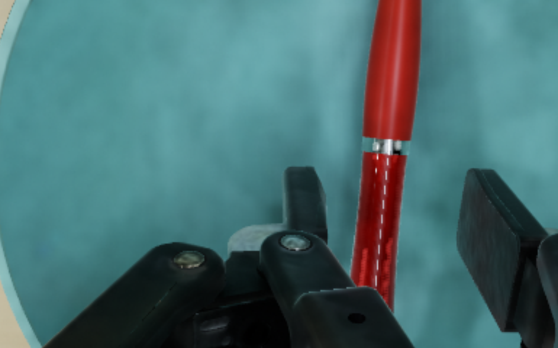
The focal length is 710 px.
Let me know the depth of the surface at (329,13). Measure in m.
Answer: About 0.187m from the camera.
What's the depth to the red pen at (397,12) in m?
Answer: It's 0.171m away.
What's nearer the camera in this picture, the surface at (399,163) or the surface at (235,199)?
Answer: I'd say the surface at (399,163).
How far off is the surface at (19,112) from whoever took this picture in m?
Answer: Roughly 0.140m from the viewpoint.
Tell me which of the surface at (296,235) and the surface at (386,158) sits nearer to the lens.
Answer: It looks like the surface at (296,235) is nearer.
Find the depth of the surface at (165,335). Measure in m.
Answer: The camera is 0.105m from the surface at (165,335).
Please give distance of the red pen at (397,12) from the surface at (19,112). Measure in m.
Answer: Looks like 0.090m.
